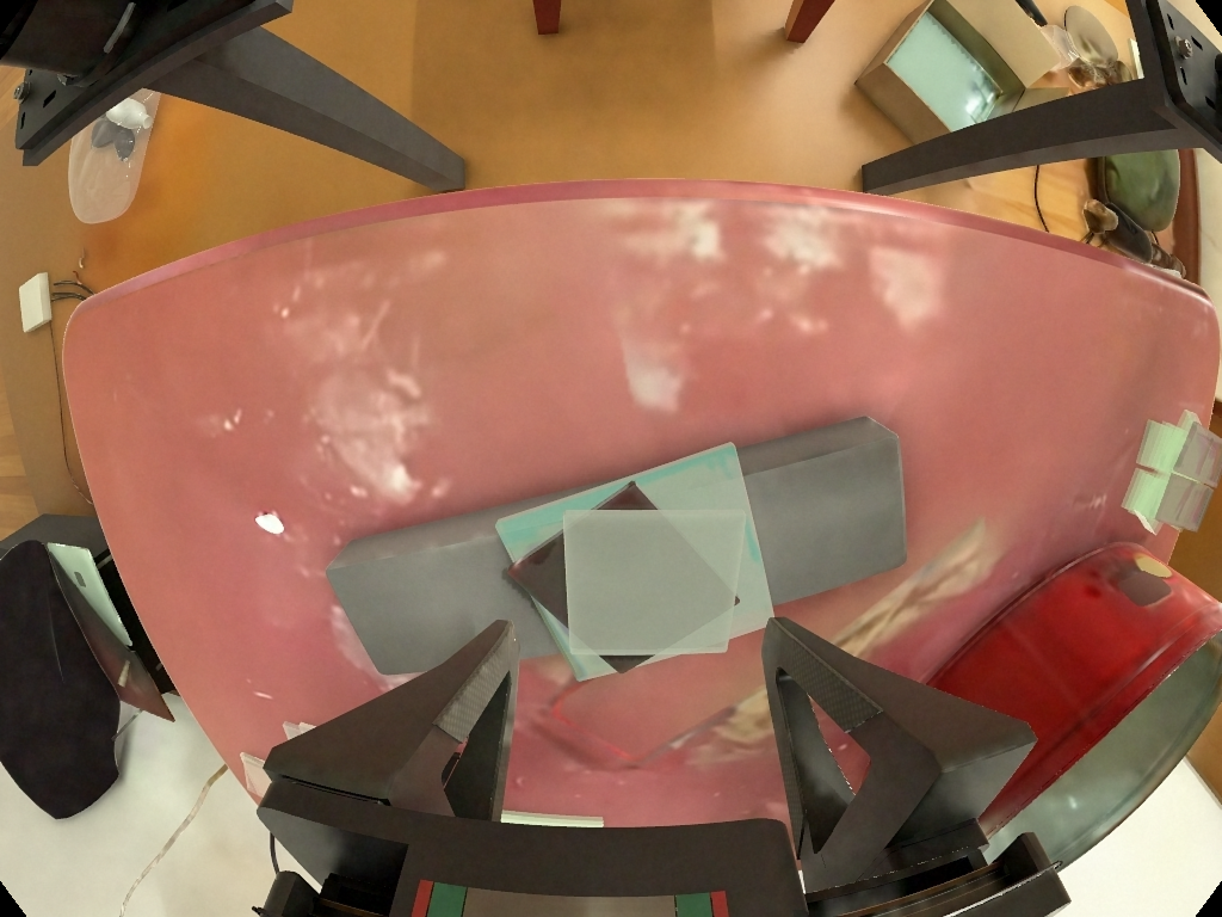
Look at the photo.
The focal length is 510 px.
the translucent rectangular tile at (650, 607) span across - 52 mm
